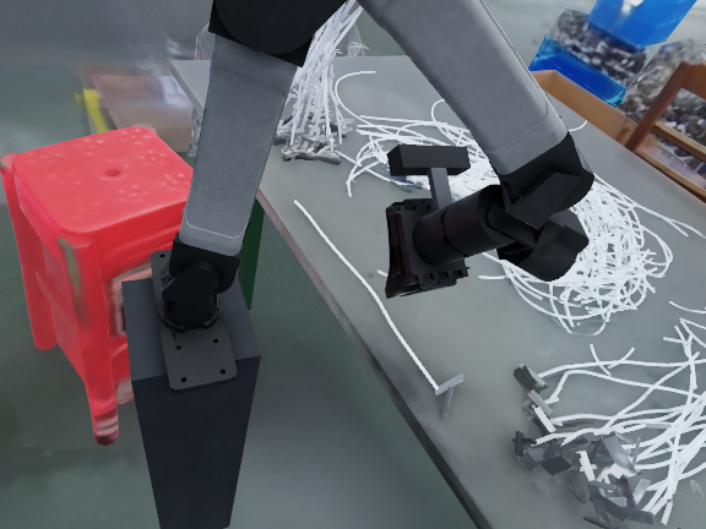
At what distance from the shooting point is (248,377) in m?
0.571

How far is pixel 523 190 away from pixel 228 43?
0.247 metres

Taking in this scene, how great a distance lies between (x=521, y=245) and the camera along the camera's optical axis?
43.5 centimetres

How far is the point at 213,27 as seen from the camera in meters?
0.285

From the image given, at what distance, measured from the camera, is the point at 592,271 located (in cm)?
80.1

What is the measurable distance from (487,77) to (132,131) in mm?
845

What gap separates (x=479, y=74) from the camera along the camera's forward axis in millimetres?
316

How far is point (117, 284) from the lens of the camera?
2.763ft

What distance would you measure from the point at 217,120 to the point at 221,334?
0.269 meters

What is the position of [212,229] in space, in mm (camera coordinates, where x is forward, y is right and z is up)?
(412, -126, 31)

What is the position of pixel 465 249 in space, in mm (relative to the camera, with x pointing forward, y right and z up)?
(443, 107, 15)

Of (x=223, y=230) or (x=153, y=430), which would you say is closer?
(x=223, y=230)

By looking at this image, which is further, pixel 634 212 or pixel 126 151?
pixel 634 212

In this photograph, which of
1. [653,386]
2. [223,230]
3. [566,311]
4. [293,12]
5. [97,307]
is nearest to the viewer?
[293,12]

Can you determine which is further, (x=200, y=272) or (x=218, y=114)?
(x=200, y=272)

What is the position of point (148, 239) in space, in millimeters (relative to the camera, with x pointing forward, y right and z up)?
(819, -364, 45)

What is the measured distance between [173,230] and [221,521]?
0.638 metres

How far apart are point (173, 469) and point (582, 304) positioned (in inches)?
26.88

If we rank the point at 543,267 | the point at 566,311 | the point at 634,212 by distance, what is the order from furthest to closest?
the point at 634,212
the point at 566,311
the point at 543,267

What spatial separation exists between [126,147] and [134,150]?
0.050 ft

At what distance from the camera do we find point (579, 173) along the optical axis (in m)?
0.364

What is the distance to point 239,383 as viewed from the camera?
0.575m

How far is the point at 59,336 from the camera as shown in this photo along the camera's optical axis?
112.4cm
